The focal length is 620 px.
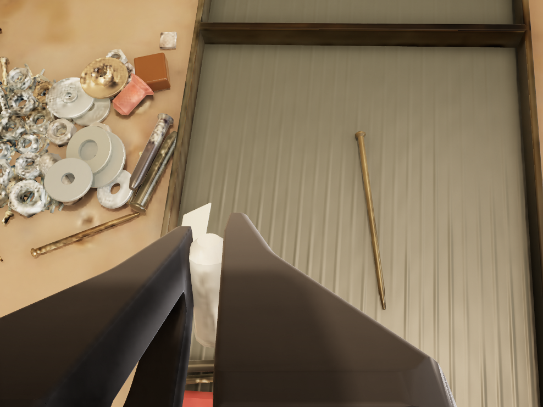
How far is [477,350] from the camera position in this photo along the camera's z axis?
9.28 inches

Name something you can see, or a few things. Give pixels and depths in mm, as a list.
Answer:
- thin brass-brown nail [382, 294]: 245 mm
- nut [34, 171]: 282 mm
- grey metal washer [64, 194]: 268 mm
- brass-gold washer [88, 83]: 295 mm
- wide washer [59, 93]: 295 mm

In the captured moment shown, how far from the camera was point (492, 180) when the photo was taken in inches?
10.26

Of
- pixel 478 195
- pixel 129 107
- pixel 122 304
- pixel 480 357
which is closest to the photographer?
pixel 122 304

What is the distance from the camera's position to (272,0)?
307 mm

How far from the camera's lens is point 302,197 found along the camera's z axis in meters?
0.266

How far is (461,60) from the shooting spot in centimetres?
28.4

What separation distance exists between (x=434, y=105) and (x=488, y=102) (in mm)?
23

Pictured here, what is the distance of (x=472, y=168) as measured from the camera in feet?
0.865

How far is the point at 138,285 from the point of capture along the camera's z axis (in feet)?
0.273

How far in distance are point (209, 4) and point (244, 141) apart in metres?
0.077

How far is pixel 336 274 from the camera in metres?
0.252

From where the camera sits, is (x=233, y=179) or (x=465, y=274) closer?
(x=465, y=274)

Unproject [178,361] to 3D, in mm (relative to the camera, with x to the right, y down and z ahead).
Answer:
(-16, 28, 110)

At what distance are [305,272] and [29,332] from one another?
19.2 centimetres

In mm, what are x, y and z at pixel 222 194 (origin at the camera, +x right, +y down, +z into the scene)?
(-21, -4, 270)

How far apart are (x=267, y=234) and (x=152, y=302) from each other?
17.3 centimetres

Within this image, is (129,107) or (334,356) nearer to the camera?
(334,356)
